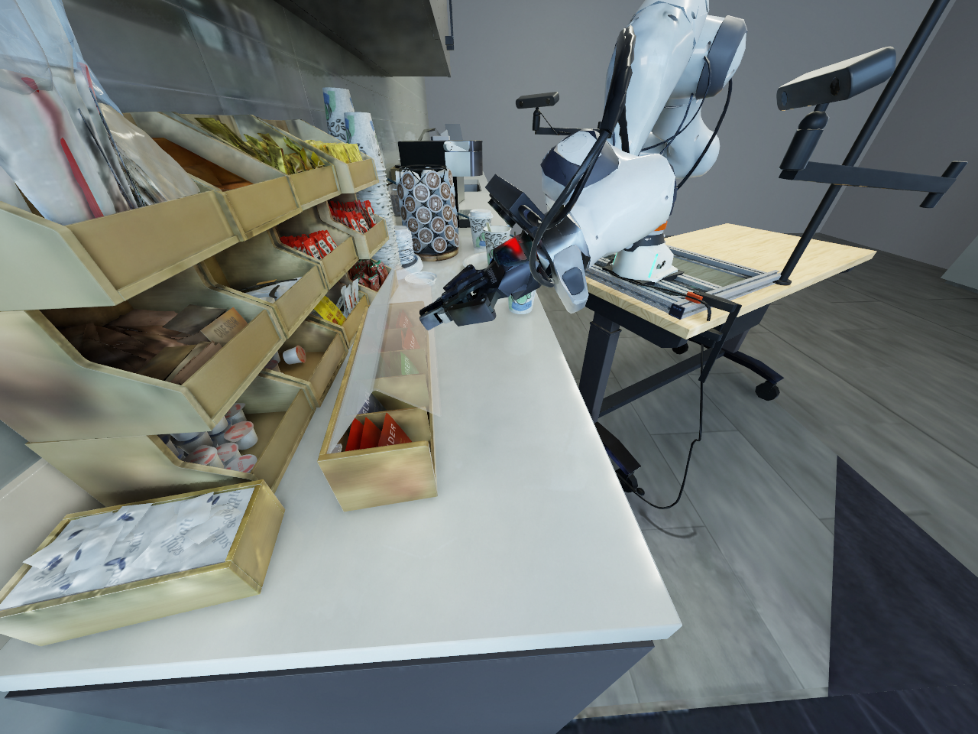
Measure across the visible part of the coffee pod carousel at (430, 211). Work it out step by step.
Actual size: about 17.1 cm
Endpoints: (401, 215), (452, 209)
Size in the image = sqrt((452 - 401)^2 + (215 - 209)^2) = 51 px
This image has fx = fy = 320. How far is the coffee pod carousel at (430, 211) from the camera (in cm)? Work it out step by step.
Depth = focal length * actual size / size in the image = 320 * 17.1 / 51 = 107.3 cm
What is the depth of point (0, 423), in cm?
28.6
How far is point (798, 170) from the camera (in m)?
0.42
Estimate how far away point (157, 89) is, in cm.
44.4
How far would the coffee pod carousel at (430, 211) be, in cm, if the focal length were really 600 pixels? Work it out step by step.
Depth = focal length * actual size / size in the image = 600 * 17.1 / 51 = 201.2 cm
